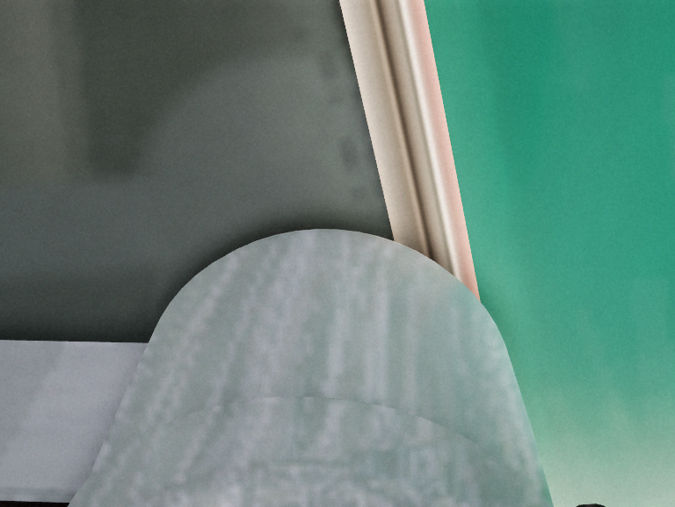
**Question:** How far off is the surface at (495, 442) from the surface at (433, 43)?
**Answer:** 52 millimeters.

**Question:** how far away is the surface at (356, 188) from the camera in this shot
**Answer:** 137 millimeters.

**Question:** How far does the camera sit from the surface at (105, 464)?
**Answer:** 99 millimeters.

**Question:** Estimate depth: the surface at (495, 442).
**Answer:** 102 millimeters.

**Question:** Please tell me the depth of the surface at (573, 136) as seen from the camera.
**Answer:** 135 millimeters.

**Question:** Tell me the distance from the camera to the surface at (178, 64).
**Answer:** 128 millimeters.

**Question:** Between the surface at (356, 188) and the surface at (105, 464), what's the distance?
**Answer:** 55 millimeters.

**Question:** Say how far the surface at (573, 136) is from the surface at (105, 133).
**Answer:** 62 millimeters.

